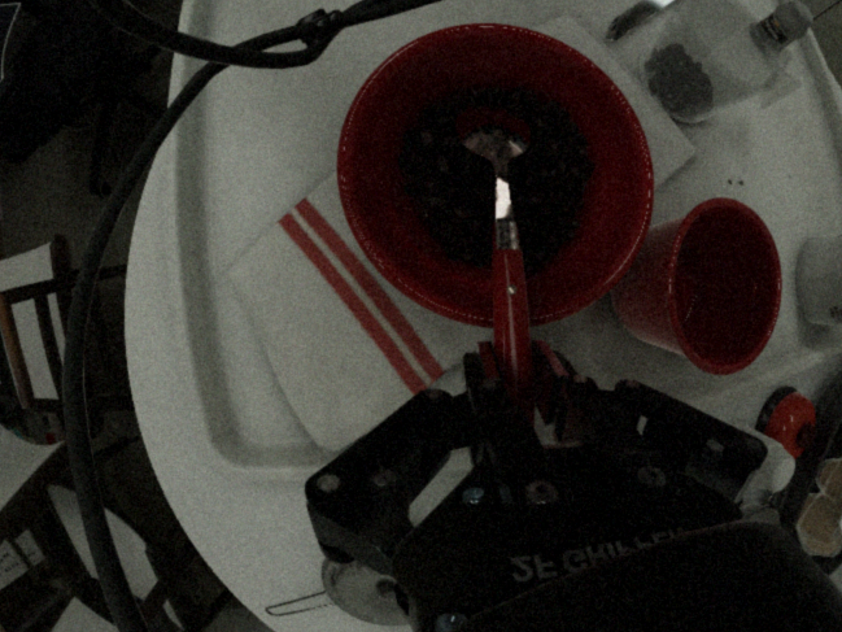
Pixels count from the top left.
Is the clear plastic container at [707, 25] at a distance of less than 50 cm from the tips of the gripper fingers? Format: JSON
=> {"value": true}
the 3d offset from hand to the red mug at [688, 286] in hand frame
In cm, please. Format: JSON Count right and down and forward as positive.
=> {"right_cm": 15, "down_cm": -2, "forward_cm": 7}
Distance from the jaw tips to the red bowl at [361, 144] along the approach axis (cm)? Format: JSON
=> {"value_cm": 4}
the move, not forward, that aims the claw at the red bowl at [361, 144] (cm)? Format: JSON Positive means right and down.
=> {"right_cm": -7, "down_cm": -10}
